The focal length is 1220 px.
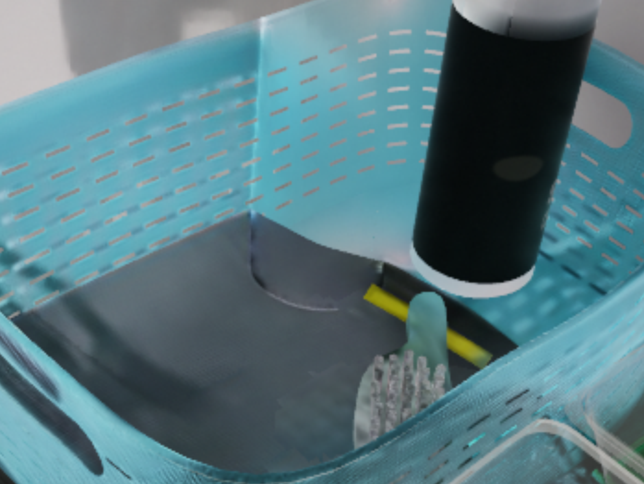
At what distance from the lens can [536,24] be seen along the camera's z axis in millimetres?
410

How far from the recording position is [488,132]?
43.7 centimetres

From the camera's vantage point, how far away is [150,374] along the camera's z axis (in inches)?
16.63

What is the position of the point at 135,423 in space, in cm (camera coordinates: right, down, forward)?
(-6.2, 6.0, 40.5)

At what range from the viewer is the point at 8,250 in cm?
42.4

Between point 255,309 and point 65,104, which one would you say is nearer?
point 65,104

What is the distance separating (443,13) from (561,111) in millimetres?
104

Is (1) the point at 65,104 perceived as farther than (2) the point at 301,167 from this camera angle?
No

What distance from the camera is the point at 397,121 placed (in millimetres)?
537

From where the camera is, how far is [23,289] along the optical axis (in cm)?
43.2

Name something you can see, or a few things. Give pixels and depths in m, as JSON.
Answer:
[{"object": "blue basket", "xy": [572, 302], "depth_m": 0.491}]

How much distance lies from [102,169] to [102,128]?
15 mm

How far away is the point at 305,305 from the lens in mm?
463

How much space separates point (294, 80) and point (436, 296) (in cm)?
10.7

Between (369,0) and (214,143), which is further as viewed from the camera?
(369,0)

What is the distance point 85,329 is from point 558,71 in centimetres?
18.6

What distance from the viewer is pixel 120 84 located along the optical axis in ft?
1.453

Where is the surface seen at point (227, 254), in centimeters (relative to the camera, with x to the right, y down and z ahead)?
(-3.6, 0.5, 46.5)
